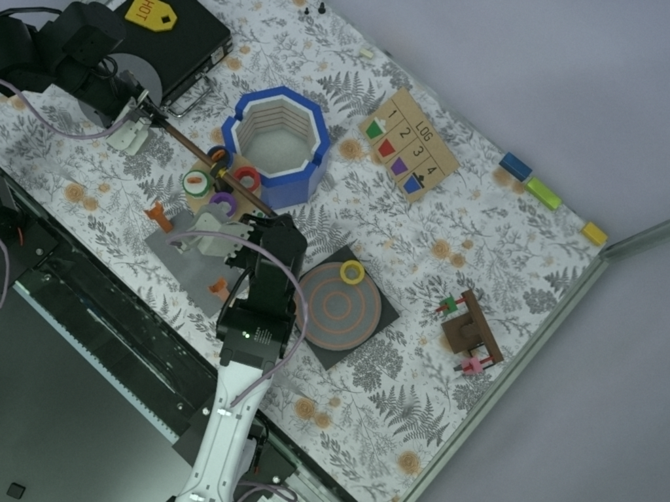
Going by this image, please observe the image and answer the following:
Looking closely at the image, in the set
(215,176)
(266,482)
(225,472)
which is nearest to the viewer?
(225,472)

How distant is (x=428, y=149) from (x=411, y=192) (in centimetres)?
9.3

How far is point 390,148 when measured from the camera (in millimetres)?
1273

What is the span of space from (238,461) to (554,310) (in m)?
0.792

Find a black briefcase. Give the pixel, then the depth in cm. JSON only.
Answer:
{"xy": [178, 74], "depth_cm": 123.6}

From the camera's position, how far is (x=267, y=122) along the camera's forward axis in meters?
1.232

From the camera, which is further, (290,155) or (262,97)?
(290,155)

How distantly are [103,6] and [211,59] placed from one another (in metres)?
0.480

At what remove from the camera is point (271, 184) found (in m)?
1.111

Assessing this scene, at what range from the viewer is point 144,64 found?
1.228 metres

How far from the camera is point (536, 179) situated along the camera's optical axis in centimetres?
128.7

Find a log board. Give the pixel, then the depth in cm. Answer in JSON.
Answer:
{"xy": [398, 149], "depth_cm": 126.4}

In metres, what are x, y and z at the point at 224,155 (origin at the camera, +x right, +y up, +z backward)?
(-0.182, 0.157, -1.039)

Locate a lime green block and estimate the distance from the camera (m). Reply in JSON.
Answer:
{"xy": [544, 197], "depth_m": 1.280}

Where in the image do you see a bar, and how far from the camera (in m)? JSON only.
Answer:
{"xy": [195, 151], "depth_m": 0.973}

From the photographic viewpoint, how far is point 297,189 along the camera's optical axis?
1165 mm

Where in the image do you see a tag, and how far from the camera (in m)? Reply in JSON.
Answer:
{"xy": [155, 10], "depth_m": 1.256}

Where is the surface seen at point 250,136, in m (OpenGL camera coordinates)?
(-0.167, 0.226, -1.241)

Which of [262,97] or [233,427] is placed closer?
[233,427]

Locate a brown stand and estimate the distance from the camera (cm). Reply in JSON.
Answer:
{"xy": [479, 330], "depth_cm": 109.5}

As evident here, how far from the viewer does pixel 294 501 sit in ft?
3.403

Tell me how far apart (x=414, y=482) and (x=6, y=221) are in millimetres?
884

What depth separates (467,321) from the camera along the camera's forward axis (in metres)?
1.218
